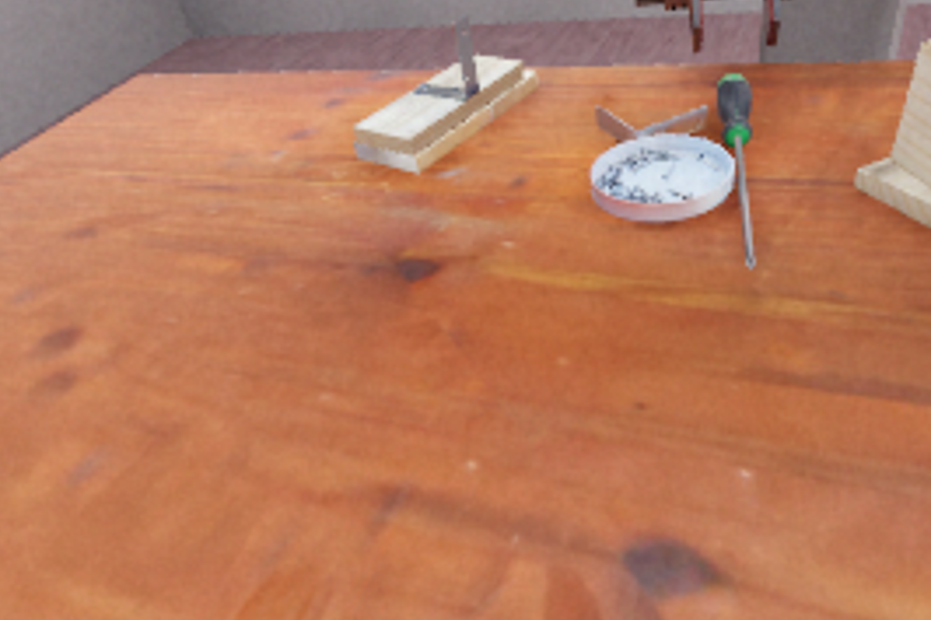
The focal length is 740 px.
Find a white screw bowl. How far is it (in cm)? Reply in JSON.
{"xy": [708, 197], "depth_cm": 47.4}
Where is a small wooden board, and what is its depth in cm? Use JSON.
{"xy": [512, 92], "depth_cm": 65.2}
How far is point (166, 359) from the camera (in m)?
0.464
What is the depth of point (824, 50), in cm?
85.3
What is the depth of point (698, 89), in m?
0.622
